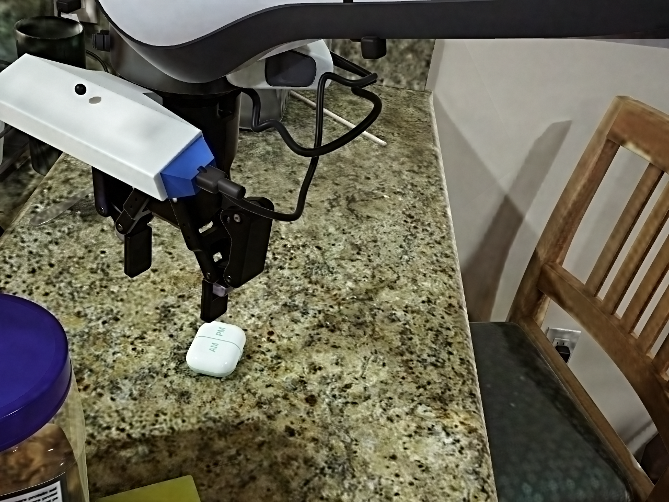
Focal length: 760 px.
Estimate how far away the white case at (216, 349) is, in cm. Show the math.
Physical span: about 4.6 cm
Edges: (191, 343), (241, 355)
Apparent span = sqrt((241 - 191)^2 + (355 - 343)^2) = 51 px
Depth = focal length * physical span / apparent span = 760 * 4.6 / 51 = 68.5 cm
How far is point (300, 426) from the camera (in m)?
0.636
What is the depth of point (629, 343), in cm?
118.6
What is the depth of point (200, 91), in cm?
43.0
